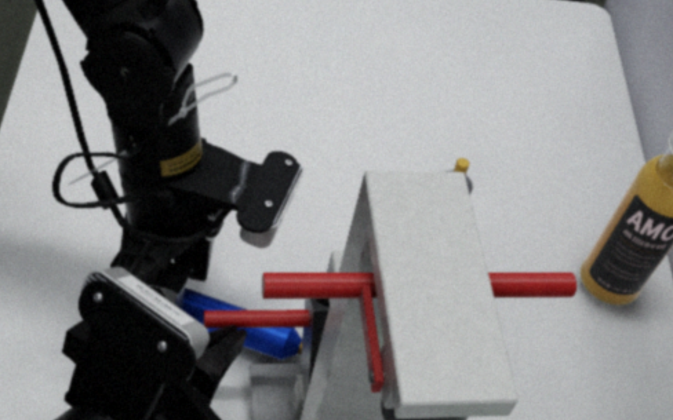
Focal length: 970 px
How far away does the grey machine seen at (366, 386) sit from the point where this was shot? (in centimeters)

58.0

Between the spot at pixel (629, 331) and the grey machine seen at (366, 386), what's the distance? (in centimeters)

32.8

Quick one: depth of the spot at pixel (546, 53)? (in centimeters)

102.5

